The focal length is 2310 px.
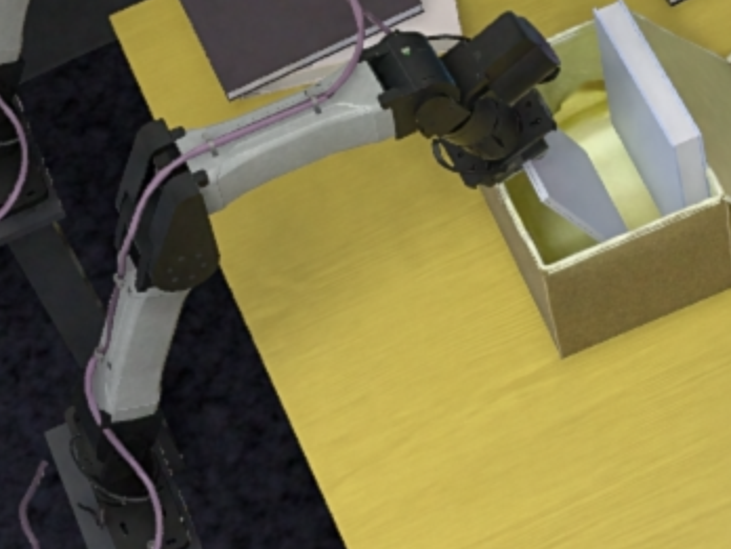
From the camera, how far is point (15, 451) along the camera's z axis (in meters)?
3.252

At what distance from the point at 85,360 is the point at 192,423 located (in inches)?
14.02

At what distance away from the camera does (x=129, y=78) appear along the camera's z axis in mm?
3562

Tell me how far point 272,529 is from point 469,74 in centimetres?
122.3

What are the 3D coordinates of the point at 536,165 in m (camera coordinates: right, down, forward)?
(0.162, -0.103, 2.182)

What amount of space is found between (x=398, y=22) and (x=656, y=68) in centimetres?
41.2

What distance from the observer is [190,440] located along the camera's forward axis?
3.208 meters

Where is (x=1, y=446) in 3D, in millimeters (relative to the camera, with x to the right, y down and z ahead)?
(-507, 240, 3260)

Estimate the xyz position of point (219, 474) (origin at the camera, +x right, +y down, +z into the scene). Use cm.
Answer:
(-19.8, 27.1, 317.2)

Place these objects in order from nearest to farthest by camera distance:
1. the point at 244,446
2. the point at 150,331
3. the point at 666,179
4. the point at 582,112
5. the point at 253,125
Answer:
1. the point at 253,125
2. the point at 150,331
3. the point at 666,179
4. the point at 582,112
5. the point at 244,446

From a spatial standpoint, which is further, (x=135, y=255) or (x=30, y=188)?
(x=30, y=188)

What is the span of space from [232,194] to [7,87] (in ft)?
1.817

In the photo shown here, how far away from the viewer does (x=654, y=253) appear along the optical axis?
7.272 ft

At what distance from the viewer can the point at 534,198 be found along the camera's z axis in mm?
2415

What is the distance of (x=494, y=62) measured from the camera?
201.4 cm

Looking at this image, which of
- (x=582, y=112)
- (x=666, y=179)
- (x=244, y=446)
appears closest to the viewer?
(x=666, y=179)

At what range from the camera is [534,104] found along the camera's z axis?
6.989ft

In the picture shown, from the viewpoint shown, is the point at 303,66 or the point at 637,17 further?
the point at 303,66

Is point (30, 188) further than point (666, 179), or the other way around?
point (30, 188)

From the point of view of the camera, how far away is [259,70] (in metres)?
2.520

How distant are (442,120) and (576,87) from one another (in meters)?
0.413

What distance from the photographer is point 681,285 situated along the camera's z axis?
228.1 centimetres

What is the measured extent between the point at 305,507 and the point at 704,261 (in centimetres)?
100.7
